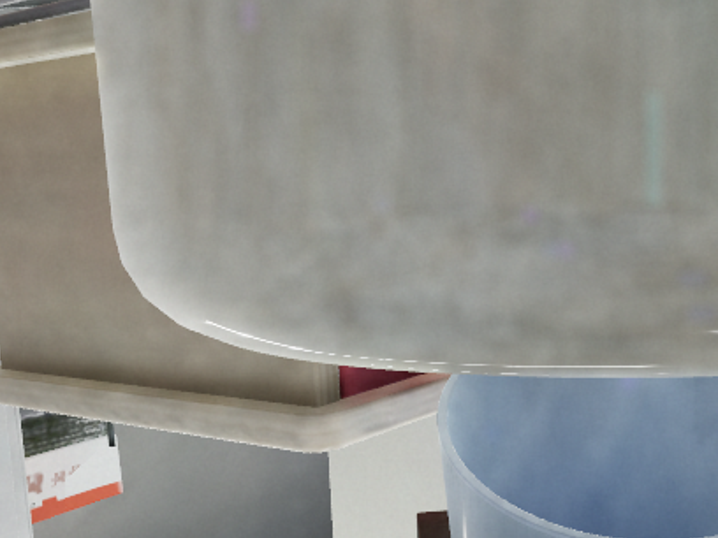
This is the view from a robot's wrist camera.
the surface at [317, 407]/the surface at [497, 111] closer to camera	The surface at [497, 111].
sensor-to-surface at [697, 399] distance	6.1 inches.
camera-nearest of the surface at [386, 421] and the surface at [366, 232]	The surface at [366, 232].
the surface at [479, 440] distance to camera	6.0 inches.
